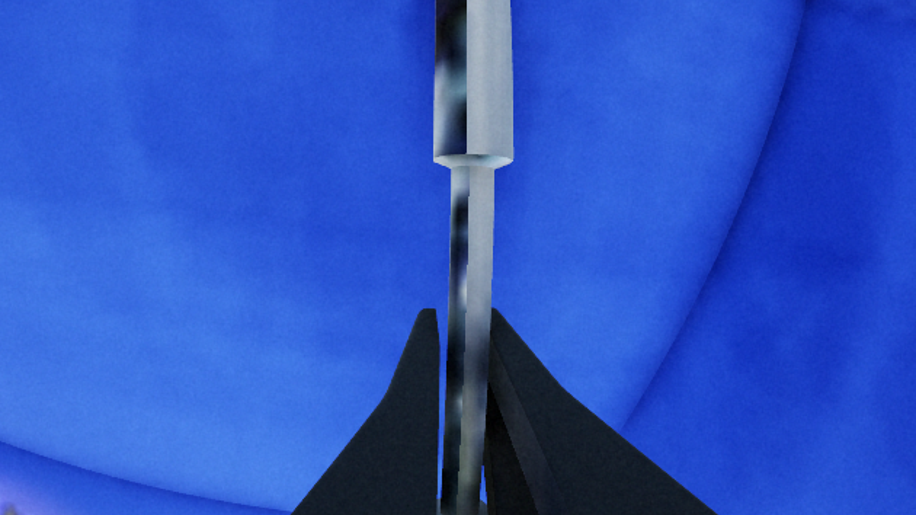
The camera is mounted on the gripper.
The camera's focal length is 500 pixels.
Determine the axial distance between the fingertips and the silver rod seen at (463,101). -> 8 mm.
